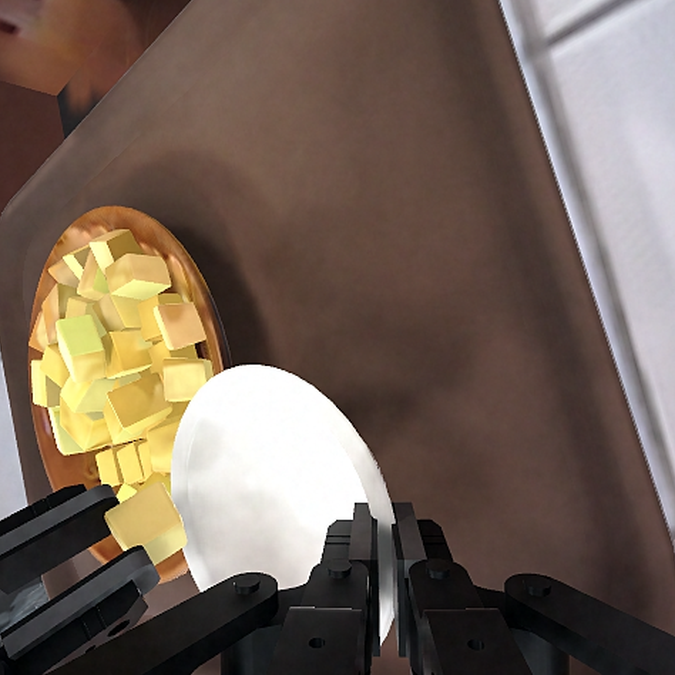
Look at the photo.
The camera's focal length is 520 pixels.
dist the surface at column 138, row 570 to the potato cube at column 138, row 275 (cm)? Digits only.
13.2
Which of the potato cube at column 138, row 275 or the surface at column 406, row 445 is the shorter distance from the camera?
surface at column 406, row 445
what is distance of the surface at column 402, row 124 to the camera
[cm] Digits only.
19.1
